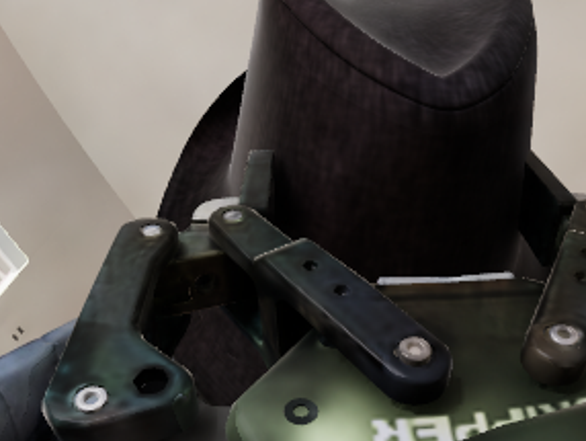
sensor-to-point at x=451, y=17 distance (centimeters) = 16.4
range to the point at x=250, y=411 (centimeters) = 7.3
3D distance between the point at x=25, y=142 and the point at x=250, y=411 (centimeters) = 206.2
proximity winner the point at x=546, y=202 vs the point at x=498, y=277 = point at x=498, y=277
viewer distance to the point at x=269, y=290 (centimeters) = 9.7
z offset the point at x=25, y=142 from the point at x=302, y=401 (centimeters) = 174.4
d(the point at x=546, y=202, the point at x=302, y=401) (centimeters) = 9.5
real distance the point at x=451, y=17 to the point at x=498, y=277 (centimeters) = 10.6
